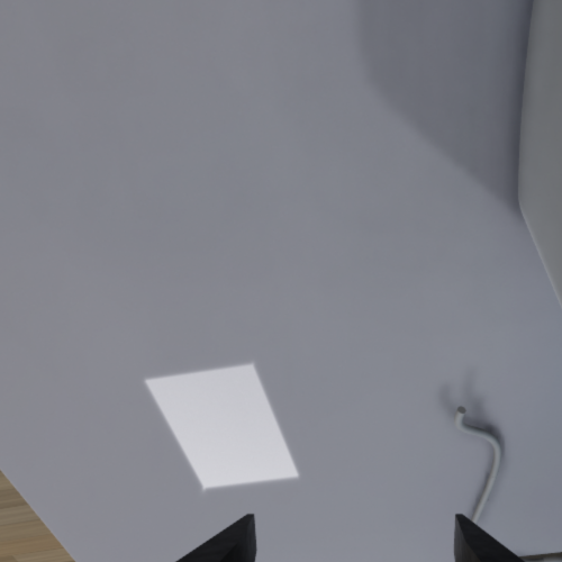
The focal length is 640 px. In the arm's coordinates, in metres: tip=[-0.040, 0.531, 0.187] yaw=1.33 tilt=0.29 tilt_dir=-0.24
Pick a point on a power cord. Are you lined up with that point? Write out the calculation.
Power cord: pixel (465, 427)
Going straight down, the gripper lands at: (367, 105)
Offset right in the picture ≈ 0.074 m
Offset up in the picture ≈ -0.246 m
Picture right, in the arm's axes = (cos(yaw), sin(yaw)) = (cos(1.33), sin(1.33)) = (0.238, 0.971)
Picture up, in the arm's axes = (-sin(yaw), cos(yaw)) = (-0.971, 0.238)
Move = offset right × picture right + offset up × picture up = 0.074 × (0.238, 0.971) + (-0.246) × (-0.971, 0.238) = (0.256, 0.013) m
Target = tip + move = (-0.040, 0.531) + (0.256, 0.013) = (0.216, 0.544) m
Distance to move = √(0.256² + 0.013²) = 0.256 m
Lined up (within 0.02 m)? 0.256 ≥ 0.02, so no
